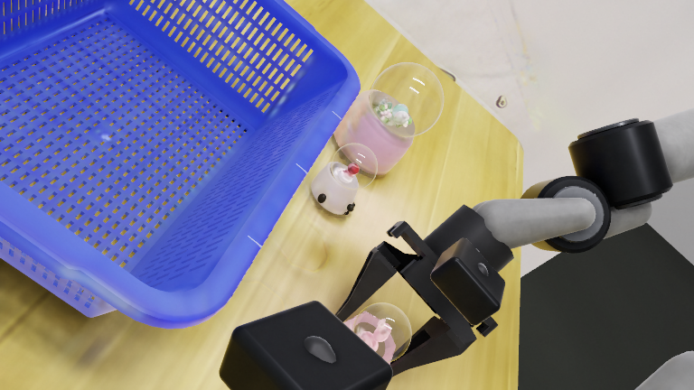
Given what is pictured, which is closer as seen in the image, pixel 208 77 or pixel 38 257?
pixel 38 257

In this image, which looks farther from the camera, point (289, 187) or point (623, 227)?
point (623, 227)

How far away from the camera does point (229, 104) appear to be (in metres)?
0.537

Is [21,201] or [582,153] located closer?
[21,201]

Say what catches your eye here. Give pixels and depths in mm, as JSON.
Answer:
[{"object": "blue plastic basket", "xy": [276, 149], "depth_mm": 433}, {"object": "small white snow globe", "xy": [332, 183], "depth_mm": 535}]

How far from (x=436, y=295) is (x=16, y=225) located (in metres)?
0.274

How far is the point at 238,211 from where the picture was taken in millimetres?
354

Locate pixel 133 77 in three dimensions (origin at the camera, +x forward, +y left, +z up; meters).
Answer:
(0.484, 0.178, 0.098)

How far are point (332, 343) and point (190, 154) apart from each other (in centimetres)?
31.4

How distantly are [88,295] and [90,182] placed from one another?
0.366 ft

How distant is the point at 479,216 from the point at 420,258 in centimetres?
5.4

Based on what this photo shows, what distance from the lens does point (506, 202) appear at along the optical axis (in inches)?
16.98

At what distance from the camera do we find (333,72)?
0.520 m

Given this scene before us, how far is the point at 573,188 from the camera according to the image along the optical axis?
0.428m

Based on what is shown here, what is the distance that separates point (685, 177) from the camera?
0.483 meters

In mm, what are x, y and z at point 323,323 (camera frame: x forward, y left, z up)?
(203, 8, -45)

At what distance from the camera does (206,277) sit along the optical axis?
0.292m

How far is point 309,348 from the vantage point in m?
0.188
